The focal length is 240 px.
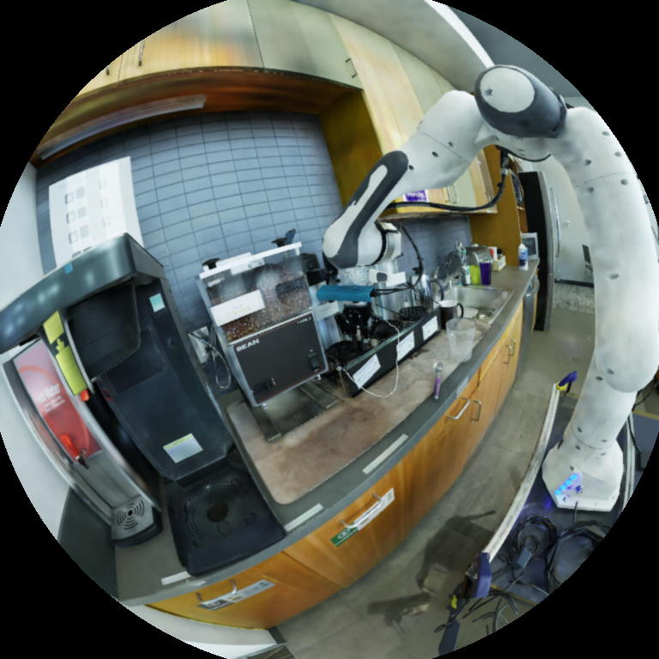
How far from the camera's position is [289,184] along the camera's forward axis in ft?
2.653

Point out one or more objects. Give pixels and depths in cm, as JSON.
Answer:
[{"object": "black coffee machine", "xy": [233, 509], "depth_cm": 34.8}, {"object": "countertop mat", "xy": [315, 445], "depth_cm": 49.5}, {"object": "cabinet door", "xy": [341, 69], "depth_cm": 49.4}]

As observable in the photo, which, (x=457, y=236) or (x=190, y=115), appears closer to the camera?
(x=190, y=115)

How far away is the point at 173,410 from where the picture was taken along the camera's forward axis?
1.228 feet

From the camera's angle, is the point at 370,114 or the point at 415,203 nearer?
the point at 415,203

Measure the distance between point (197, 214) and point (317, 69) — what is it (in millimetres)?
657

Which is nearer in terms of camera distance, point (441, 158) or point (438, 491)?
point (441, 158)

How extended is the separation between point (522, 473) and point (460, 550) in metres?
0.566

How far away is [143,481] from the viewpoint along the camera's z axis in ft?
1.110

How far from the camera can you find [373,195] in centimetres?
33.5

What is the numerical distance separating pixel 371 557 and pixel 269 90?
5.648ft

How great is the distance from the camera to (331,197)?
0.930 metres

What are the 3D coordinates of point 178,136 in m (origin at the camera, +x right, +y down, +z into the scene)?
(-0.528, -0.679, 0.515)

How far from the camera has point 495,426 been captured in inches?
48.09

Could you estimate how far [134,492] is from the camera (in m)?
0.332

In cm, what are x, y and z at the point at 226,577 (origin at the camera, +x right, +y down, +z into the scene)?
(-18.3, 44.1, 22.7)

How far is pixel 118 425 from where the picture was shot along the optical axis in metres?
0.371
